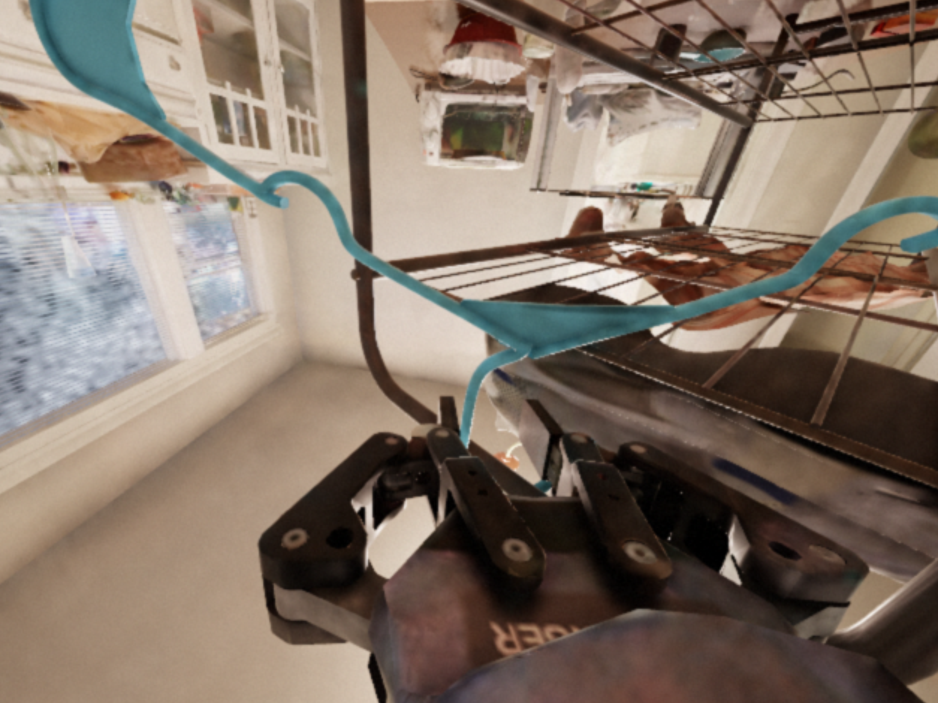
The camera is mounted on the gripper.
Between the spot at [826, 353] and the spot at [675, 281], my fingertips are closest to the spot at [826, 353].
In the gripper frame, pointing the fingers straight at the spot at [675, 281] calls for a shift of 0.203 m to the right and 0.053 m up.
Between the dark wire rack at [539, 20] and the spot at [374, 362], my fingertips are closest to the spot at [374, 362].
